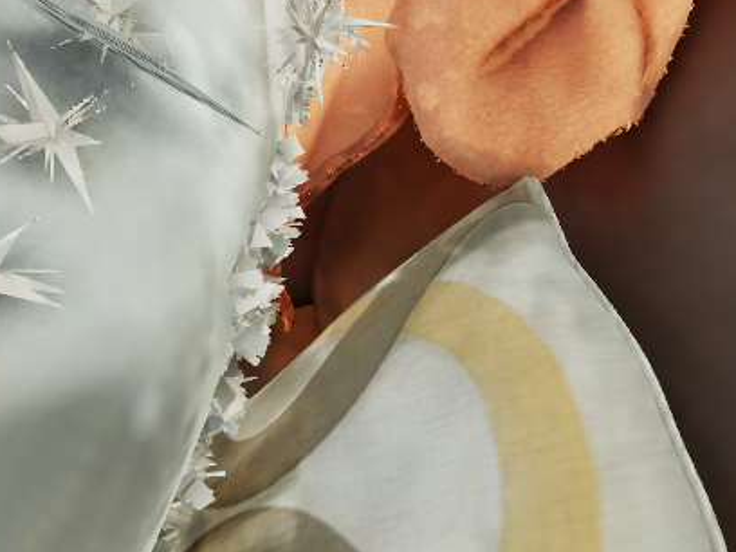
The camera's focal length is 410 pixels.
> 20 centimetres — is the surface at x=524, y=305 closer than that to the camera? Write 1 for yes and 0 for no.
1
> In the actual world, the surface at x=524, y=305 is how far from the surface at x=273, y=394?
approx. 8.0 centimetres
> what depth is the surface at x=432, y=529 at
approx. 7.5 centimetres
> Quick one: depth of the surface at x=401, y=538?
approx. 7.5 centimetres
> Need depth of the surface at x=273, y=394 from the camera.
approx. 12.8 centimetres
